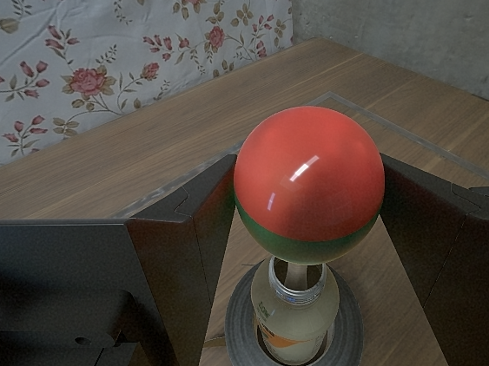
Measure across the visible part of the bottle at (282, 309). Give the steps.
Actual size: about 5.7 cm
Edges: (253, 305), (335, 318)
Size in pixels = sqrt((335 - 253)^2 + (318 - 305)^2) = 83 px
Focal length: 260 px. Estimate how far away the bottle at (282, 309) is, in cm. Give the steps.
Distance from the camera = focal length * actual size / size in pixels = 260 * 5.7 / 83 = 17.9 cm
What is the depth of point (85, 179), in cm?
46.7
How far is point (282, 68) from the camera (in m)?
0.710
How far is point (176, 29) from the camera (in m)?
0.594
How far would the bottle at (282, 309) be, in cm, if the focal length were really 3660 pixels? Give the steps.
Distance from the camera = focal length * actual size / size in pixels = 3660 * 5.7 / 83 = 251.3 cm
